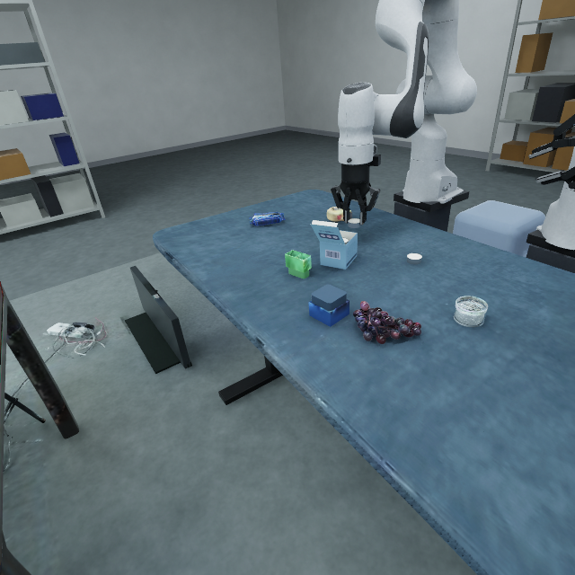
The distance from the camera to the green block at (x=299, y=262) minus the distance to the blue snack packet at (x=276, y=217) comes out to -34.3 cm.
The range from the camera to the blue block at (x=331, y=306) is 77.7 cm.
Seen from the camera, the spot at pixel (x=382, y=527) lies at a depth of 116.6 cm.
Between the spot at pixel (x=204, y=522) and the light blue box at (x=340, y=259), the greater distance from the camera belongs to the spot at pixel (x=204, y=522).
